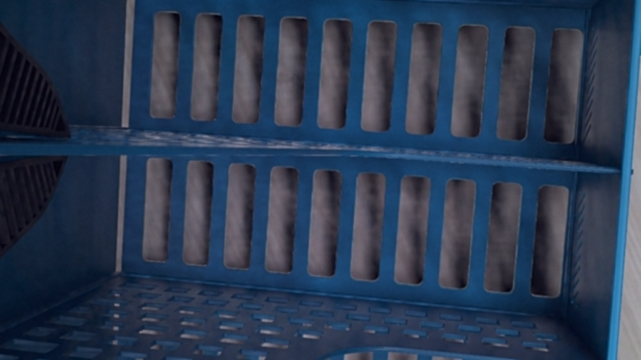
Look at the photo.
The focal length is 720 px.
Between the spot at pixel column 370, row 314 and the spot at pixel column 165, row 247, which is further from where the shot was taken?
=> the spot at pixel column 165, row 247
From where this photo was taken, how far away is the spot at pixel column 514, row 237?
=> 40.4 cm
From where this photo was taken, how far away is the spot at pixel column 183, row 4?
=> 39.8 cm
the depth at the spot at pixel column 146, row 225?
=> 43.2 cm
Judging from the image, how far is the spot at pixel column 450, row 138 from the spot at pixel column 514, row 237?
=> 7.1 cm
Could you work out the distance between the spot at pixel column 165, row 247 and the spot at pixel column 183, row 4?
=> 14.3 cm
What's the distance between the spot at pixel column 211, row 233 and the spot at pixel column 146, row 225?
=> 5.2 cm
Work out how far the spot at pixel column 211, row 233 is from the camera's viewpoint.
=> 40.3 cm
